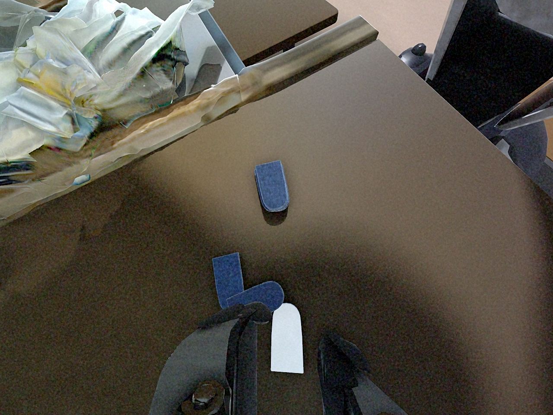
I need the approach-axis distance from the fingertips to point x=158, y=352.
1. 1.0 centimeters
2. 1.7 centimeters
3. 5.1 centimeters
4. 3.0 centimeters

4

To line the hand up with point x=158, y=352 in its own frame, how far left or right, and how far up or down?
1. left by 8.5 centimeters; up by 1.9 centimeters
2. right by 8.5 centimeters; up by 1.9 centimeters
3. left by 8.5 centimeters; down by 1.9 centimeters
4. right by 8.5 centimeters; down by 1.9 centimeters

3

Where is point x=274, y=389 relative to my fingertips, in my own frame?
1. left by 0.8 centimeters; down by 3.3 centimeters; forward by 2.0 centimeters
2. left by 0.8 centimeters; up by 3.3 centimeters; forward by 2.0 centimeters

1

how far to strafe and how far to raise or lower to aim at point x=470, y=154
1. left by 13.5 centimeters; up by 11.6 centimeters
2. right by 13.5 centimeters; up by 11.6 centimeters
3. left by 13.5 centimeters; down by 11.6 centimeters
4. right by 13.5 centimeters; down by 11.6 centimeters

2

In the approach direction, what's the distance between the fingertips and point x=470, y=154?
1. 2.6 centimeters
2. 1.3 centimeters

1

